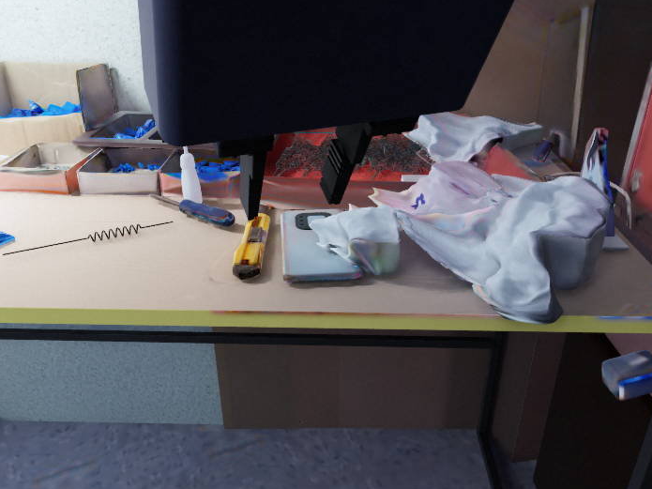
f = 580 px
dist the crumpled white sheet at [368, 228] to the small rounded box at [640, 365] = 26.7 centimeters
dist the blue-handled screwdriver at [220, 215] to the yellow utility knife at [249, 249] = 8.4 centimeters
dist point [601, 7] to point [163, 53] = 88.5 centimeters
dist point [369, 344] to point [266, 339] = 21.9 centimeters
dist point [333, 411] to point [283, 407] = 11.8 centimeters
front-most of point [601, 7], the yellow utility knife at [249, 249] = The yellow utility knife at [249, 249]
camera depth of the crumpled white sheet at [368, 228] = 57.6 centimeters
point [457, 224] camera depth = 60.7 centimeters
